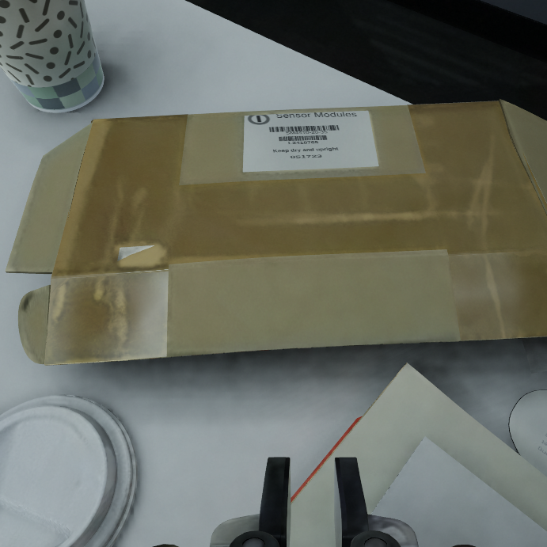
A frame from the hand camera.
**Move the jaws to point at the brown cardboard box at (392,238): how far each way?**
4.1 cm right; 5.7 cm up

**sideways + vertical offset from gripper axis to pixel (425,148)**
6.6 cm right; 10.1 cm up

**What's the left-right and up-down distance between where the gripper is pointing and pixel (5,530)?**
14.1 cm left; 7.3 cm down

**lateral offset of pixel (205,104) from the gripper fingers?**
7.4 cm left

